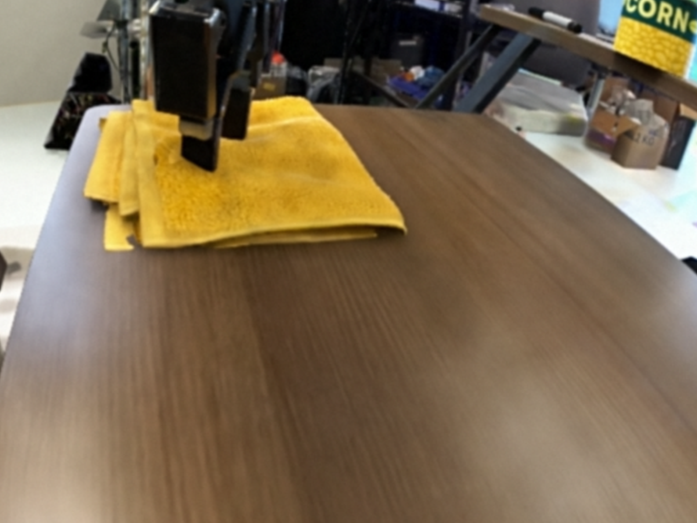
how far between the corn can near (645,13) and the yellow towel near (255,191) About 29.8 centimetres
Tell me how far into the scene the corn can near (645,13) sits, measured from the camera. About 27.8 centimetres
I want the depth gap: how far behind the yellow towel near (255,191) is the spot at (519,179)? About 12.9 centimetres
